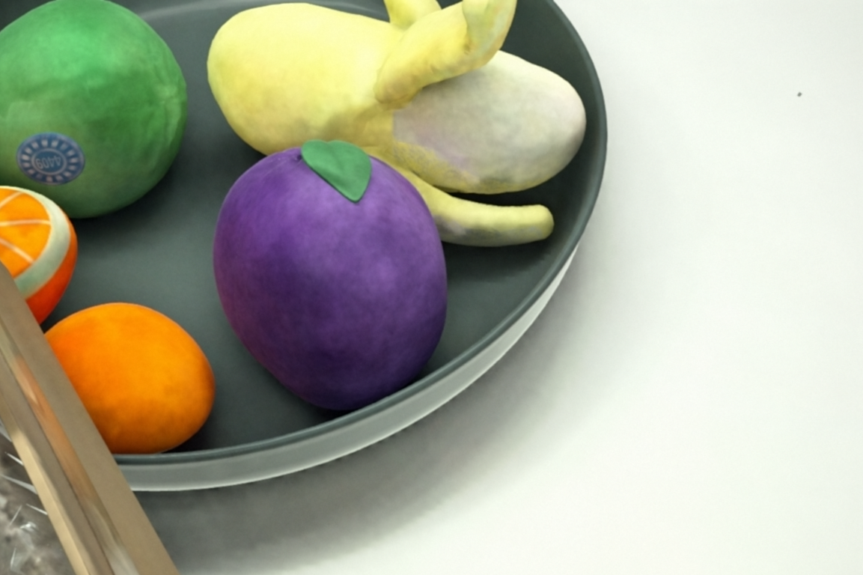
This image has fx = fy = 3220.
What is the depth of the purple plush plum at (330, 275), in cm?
96.0
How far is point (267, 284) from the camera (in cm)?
91.3
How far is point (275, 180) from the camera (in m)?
0.917
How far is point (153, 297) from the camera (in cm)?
98.5
